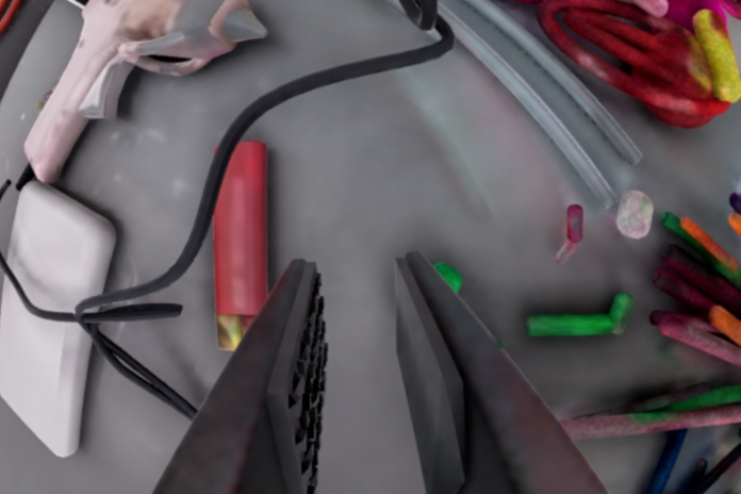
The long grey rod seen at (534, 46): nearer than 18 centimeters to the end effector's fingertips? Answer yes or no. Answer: Yes.
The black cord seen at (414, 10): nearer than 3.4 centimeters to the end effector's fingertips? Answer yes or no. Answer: No.
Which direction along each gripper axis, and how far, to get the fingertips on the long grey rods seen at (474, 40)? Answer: Right by 4.4 centimeters, up by 8.1 centimeters, forward by 5.7 centimeters.
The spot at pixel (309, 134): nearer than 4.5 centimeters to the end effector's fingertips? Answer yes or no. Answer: No.
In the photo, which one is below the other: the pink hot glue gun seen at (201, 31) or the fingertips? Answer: The fingertips.
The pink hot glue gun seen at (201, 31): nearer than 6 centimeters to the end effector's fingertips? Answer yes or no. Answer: No.
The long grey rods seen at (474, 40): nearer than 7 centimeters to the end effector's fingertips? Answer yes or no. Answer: No.
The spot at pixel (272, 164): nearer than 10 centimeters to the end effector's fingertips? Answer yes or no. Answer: Yes.
